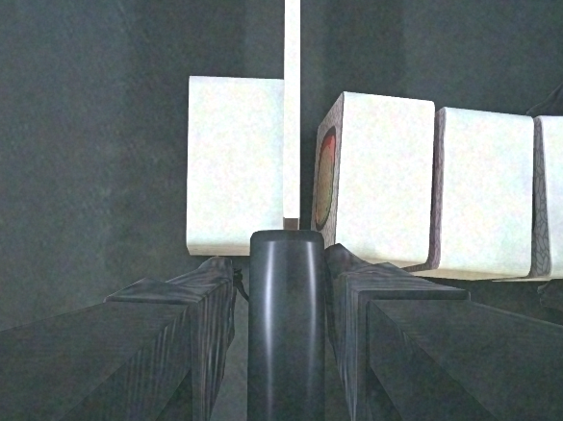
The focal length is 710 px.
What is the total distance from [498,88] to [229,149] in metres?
0.091

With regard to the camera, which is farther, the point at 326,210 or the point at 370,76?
the point at 370,76

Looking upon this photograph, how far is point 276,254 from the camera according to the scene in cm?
10.7

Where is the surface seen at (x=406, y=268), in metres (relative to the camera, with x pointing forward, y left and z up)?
(0.179, -0.032, -0.015)

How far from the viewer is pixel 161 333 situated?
0.074 meters

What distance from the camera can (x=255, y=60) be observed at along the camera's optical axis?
19.5 cm

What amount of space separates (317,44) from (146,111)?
0.050m

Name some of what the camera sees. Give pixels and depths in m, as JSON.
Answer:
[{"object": "black handled knife", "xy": [301, 403], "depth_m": 0.103}]

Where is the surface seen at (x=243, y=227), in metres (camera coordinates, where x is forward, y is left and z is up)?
(0.150, 0.008, -0.004)

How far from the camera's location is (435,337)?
6.7 centimetres

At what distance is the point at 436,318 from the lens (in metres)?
0.076

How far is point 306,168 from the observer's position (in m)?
0.192

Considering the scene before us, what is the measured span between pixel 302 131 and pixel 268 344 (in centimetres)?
9.8

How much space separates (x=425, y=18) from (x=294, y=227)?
0.113 metres

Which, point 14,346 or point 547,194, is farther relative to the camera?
point 547,194

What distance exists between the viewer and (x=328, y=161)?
167mm

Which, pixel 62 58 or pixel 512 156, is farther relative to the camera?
pixel 62 58

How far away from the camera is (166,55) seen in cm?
19.2
